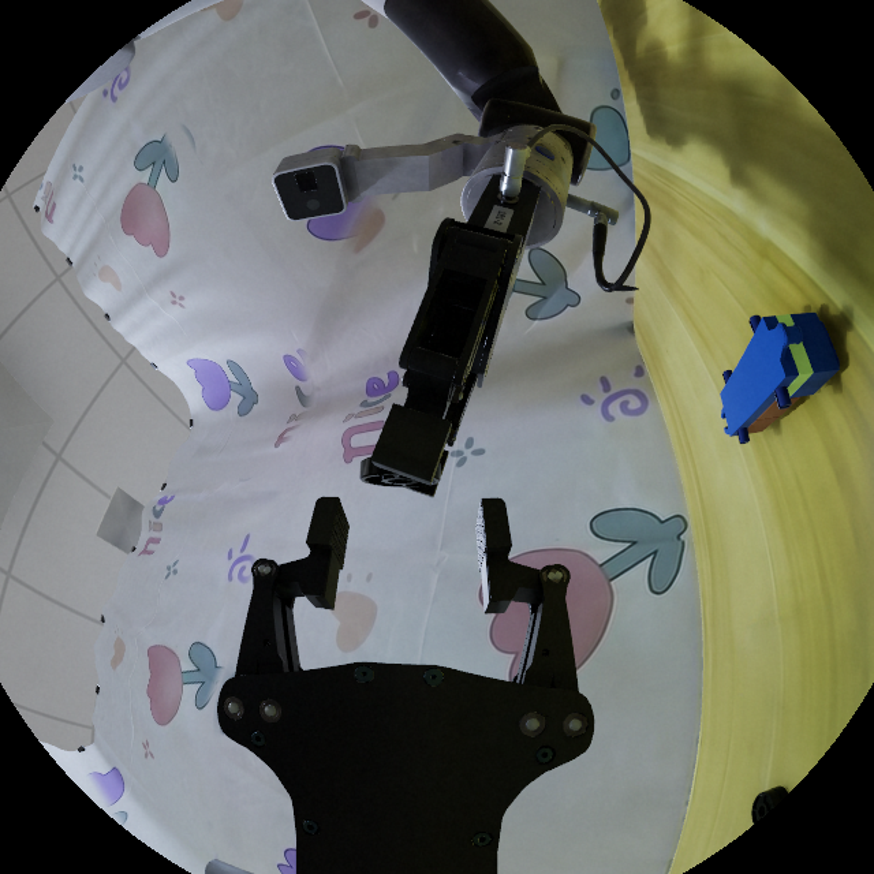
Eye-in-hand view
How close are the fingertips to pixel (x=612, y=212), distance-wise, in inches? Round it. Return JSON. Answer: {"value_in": 8}
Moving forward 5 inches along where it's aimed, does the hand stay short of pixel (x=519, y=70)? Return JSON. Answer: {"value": true}
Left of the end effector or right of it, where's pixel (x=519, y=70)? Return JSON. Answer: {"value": "right"}
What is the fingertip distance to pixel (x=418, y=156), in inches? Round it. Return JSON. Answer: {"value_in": 8}
